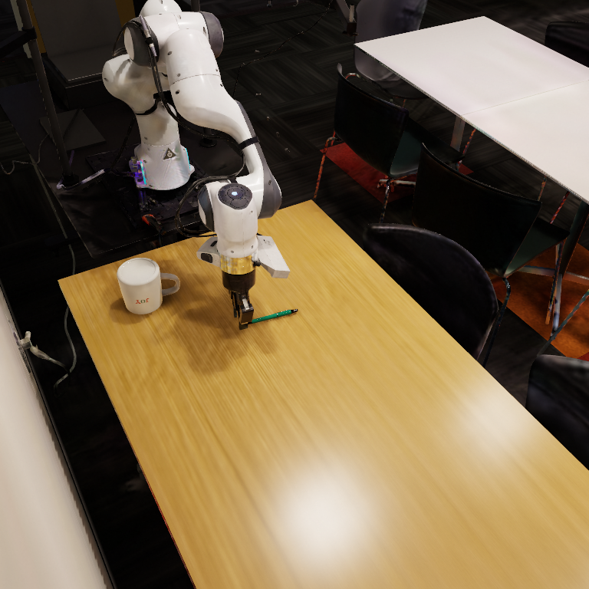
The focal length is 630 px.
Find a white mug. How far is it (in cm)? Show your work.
Pixel: (145, 274)
Edges: (124, 262), (161, 302)
Apparent size = √((161 − 124)² + (302 − 262)²) = 54 px
True size ≈ 13.1 cm
Depth = focal length × true size ÷ apparent size = 630 × 13.1 ÷ 54 = 152.8 cm
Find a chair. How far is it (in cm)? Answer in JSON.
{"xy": [458, 196], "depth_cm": 205.1}
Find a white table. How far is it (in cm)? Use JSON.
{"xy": [509, 63], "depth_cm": 274.4}
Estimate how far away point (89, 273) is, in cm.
163.0
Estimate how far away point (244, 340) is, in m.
1.47
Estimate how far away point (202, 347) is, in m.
1.45
